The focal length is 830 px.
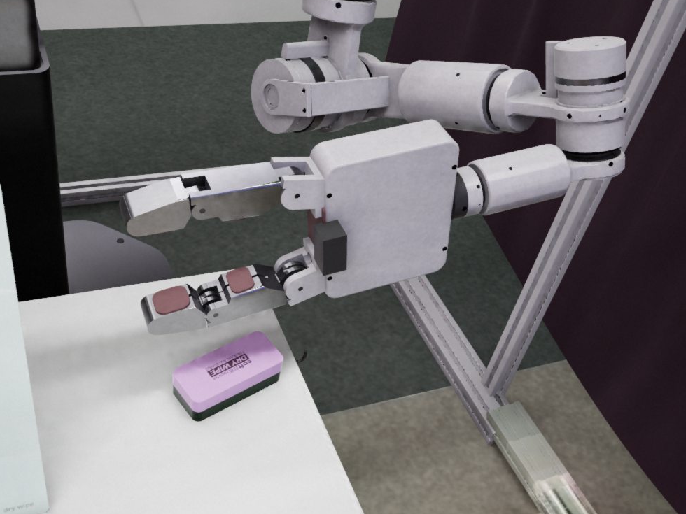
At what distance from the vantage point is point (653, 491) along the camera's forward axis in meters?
1.62

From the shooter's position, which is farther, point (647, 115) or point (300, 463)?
point (647, 115)

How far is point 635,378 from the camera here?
1627mm

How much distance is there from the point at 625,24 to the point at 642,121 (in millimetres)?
182

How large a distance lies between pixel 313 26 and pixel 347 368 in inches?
35.22

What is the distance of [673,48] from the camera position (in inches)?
45.23

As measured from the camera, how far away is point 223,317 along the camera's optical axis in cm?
75.3

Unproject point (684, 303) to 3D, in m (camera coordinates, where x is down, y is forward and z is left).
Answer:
(0.084, 1.489, -0.613)

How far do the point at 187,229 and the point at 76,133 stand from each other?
1.466ft

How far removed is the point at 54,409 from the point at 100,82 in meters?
1.68

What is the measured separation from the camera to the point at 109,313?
2.930 ft

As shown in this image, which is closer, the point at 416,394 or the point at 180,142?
the point at 416,394

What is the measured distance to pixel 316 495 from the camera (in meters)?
0.78

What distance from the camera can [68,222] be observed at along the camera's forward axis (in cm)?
151.0

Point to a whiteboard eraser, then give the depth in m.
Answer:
(193, 390), 0.800 m

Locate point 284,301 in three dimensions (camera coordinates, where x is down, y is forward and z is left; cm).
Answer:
(4.2, 76.9, 5.4)

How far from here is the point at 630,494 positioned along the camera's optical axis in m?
1.60

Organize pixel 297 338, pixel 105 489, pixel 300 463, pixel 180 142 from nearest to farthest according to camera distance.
1. pixel 105 489
2. pixel 300 463
3. pixel 297 338
4. pixel 180 142
